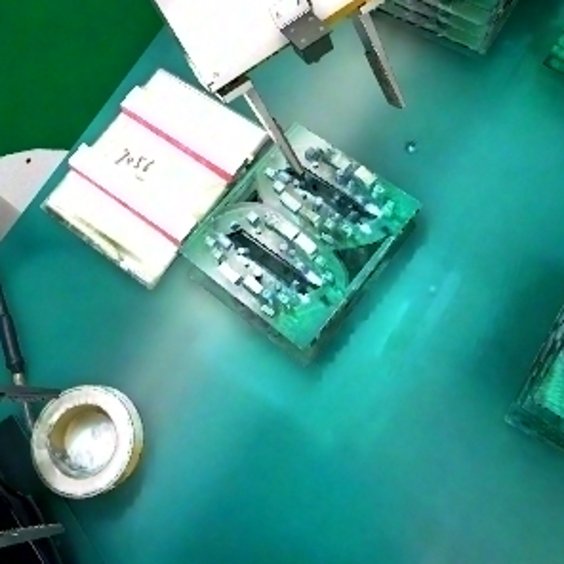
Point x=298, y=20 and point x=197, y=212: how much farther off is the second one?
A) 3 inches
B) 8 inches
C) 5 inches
B
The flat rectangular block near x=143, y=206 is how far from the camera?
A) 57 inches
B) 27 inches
B
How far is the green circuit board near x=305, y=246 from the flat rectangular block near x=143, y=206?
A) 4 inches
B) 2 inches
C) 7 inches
C
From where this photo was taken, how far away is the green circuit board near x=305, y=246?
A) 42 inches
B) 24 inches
B
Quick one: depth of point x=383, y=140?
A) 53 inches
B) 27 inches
B
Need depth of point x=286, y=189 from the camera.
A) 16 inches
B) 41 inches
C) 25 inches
C
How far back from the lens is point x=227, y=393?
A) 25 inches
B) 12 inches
A
